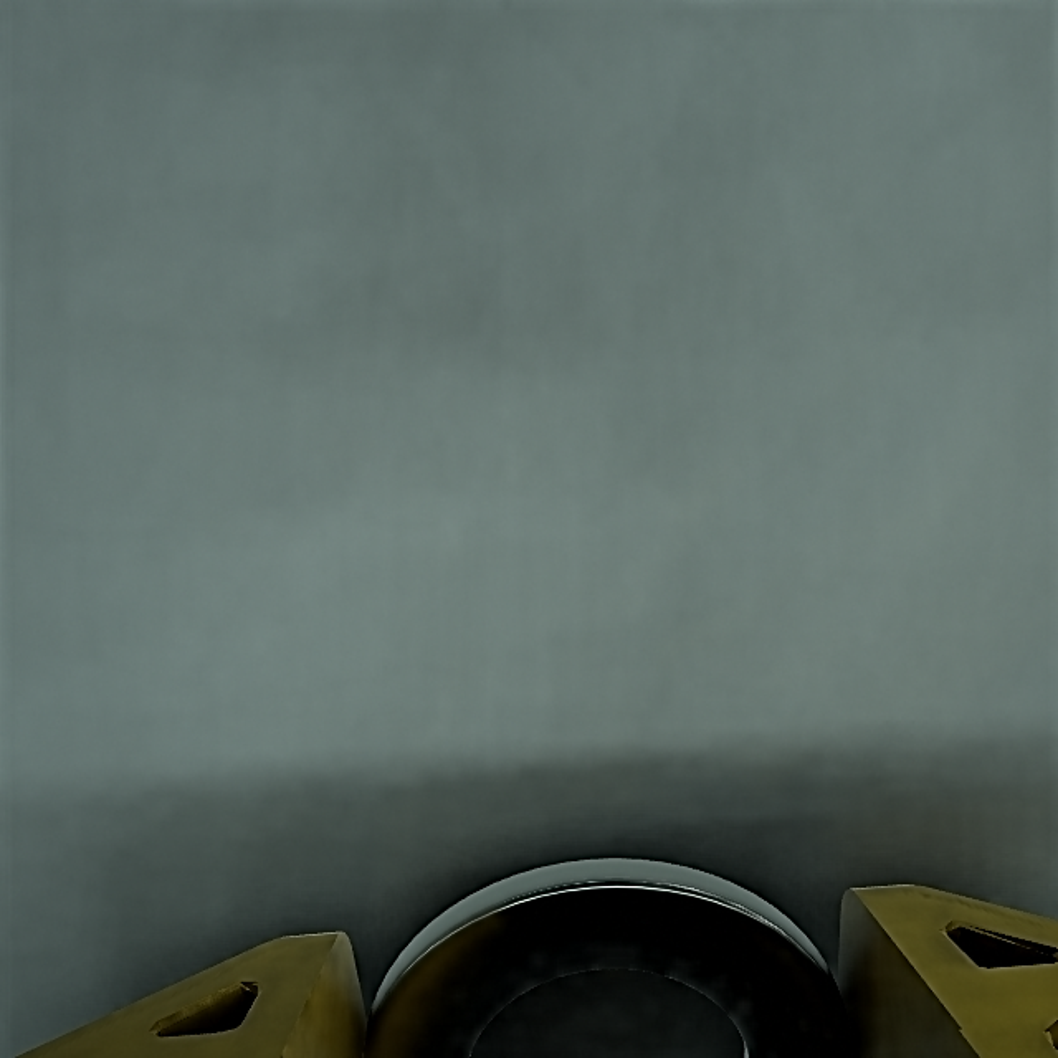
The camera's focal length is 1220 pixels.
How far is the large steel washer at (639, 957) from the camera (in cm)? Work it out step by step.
Actual span ≈ 3.0 cm
Edge pixels: (398, 957), (822, 957)
Span in the image = 822 - 398 = 424 px
Distance = focal length * actual span / span in the image = 1220 * 3.0 / 424 = 8.6 cm
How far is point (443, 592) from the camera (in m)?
0.085
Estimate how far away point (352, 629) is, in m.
0.086
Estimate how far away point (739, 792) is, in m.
0.090
